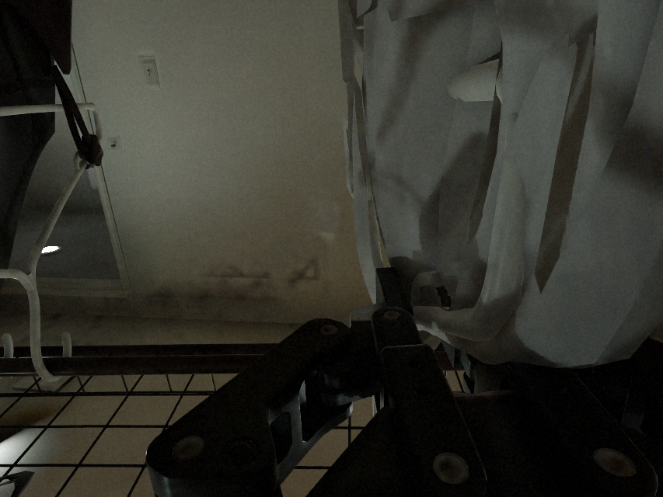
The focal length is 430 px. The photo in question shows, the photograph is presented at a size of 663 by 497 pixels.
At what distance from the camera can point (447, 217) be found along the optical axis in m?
0.11

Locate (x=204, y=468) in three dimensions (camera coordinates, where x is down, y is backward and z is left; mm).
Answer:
(38, -73, 22)

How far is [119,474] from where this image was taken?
1613 millimetres

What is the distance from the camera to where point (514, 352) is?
70 millimetres

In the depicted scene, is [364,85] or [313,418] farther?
[364,85]

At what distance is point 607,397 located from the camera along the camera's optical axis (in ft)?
0.37

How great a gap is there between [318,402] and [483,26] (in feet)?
0.33

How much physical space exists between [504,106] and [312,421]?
0.09 metres

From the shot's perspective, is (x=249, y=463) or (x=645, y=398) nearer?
(x=249, y=463)

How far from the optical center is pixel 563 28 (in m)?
0.05

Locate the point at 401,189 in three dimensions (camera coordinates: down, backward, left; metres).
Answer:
(-0.019, -0.137, -0.023)

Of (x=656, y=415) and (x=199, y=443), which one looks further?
(x=656, y=415)

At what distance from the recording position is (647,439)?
0.08 metres

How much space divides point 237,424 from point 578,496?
60 mm

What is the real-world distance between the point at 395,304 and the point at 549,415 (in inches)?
2.42

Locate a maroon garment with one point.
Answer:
[56, 23]

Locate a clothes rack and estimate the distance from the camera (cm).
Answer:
(131, 359), 38.3 cm

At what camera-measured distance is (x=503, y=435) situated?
8.0 centimetres

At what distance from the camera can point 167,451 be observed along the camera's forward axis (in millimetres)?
78
